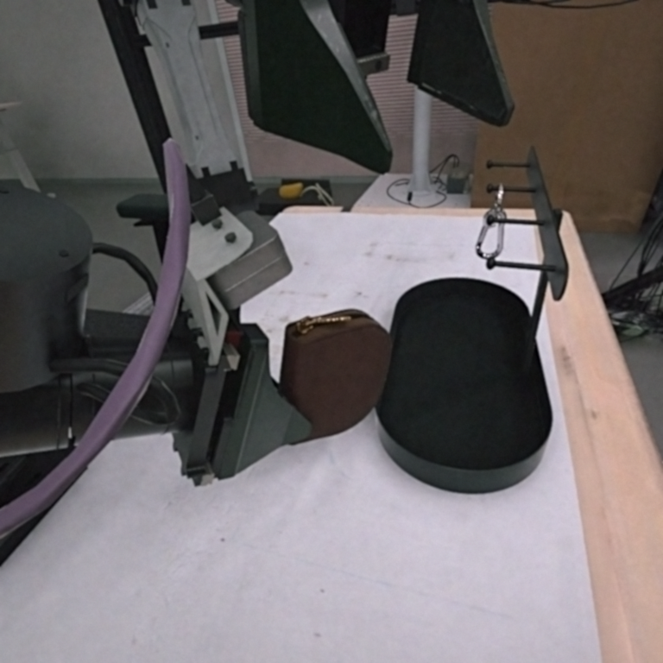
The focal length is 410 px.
[INFO] larger camera distance the brown leather wallet at (327, 389) or the surface at (443, 4): The brown leather wallet at (327, 389)
[INFO] lens-to-black stand at (470, 357) distance: 45 centimeters
[INFO] true distance the black stand at (470, 357) to the brown leather wallet at (327, 389): 22 centimeters
[INFO] the surface at (413, 298) distance from lens: 54 centimeters
[INFO] depth of the surface at (338, 96): 18 centimeters
